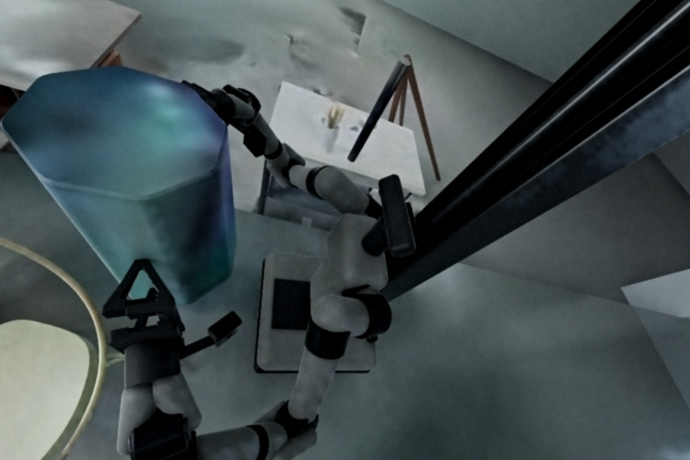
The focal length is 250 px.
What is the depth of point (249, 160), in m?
1.952
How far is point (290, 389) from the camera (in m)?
1.033
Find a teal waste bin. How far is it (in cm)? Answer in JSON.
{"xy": [178, 214], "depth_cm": 27.9}
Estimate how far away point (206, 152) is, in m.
0.279
